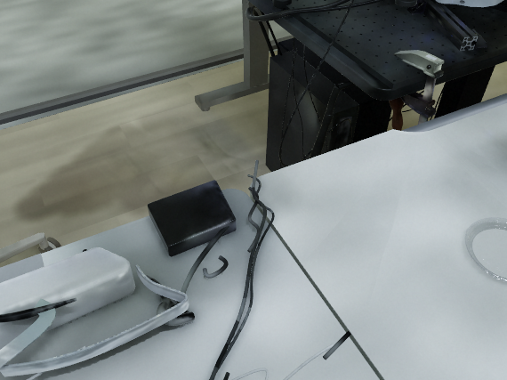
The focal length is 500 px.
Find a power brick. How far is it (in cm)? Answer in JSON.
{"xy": [197, 214], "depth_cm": 77.7}
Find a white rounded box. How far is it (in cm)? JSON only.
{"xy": [91, 282], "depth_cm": 65.4}
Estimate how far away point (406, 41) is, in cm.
106.9
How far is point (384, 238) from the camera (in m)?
0.771
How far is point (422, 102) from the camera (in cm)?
101.9
